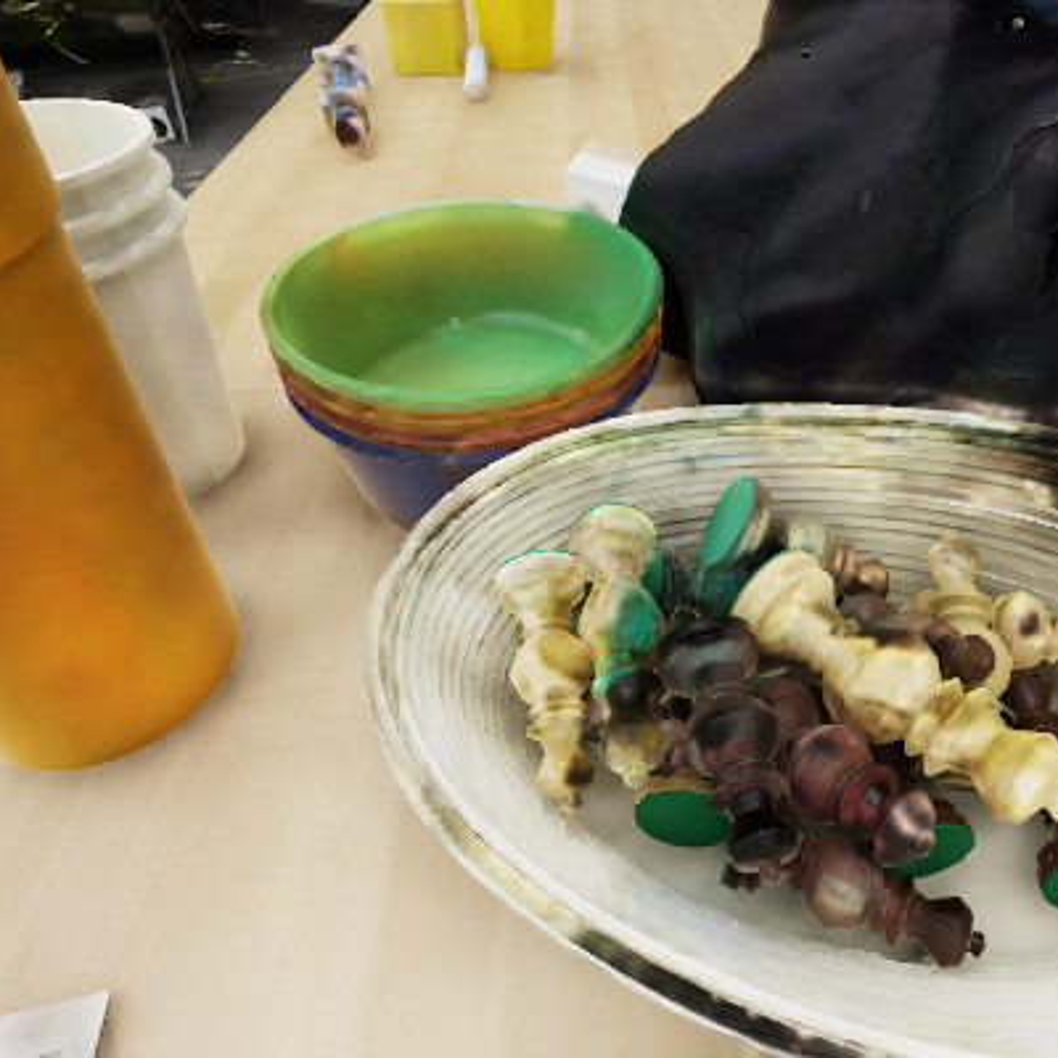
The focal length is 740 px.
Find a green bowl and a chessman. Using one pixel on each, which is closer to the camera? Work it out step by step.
Green bowl: at (400, 313), depth ~ 28.5 cm
Chessman: at (839, 794), depth ~ 15.9 cm
Depths: 15.9 < 28.5
Answer: chessman
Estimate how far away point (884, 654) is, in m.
0.17
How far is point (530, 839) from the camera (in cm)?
14.8
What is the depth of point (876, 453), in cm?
21.9
